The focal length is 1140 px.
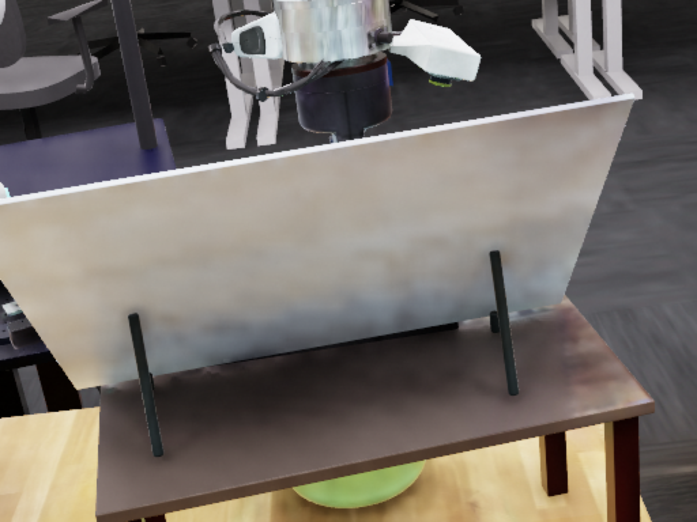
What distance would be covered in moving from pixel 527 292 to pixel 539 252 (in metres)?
0.072

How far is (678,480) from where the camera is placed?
220.3 cm

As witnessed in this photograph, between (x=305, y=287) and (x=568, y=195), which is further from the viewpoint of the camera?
(x=305, y=287)

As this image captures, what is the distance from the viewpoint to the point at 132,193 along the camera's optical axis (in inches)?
26.29

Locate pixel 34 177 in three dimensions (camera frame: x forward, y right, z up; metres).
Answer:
(2.091, -0.575, 0.153)

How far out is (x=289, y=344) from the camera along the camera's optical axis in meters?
0.915

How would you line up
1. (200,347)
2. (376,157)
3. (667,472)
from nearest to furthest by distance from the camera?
1. (376,157)
2. (200,347)
3. (667,472)

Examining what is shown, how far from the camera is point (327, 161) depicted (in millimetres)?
675

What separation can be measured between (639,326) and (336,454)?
209.6cm

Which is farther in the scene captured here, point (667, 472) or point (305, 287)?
point (667, 472)

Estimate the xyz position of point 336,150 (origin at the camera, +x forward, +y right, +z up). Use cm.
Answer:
(66.6, -0.7, 6.5)

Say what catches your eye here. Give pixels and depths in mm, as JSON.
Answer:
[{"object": "whiteboard", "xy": [232, 226], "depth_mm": 724}]

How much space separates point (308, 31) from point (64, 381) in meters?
1.744

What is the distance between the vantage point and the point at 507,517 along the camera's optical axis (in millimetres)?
1024

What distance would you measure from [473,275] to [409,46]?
180 millimetres

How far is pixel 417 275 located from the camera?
841 mm

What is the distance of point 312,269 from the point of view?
801 mm

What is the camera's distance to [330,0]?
2.726 feet
